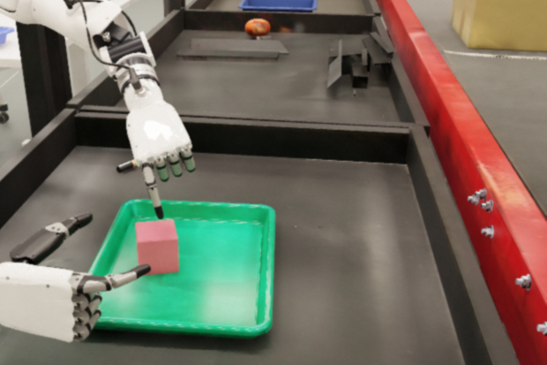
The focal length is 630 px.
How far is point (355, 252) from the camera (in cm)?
99.1
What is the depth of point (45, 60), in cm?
126.8
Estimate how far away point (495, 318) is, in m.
0.716
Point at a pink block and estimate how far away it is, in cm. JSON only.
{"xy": [150, 252], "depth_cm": 91.5}
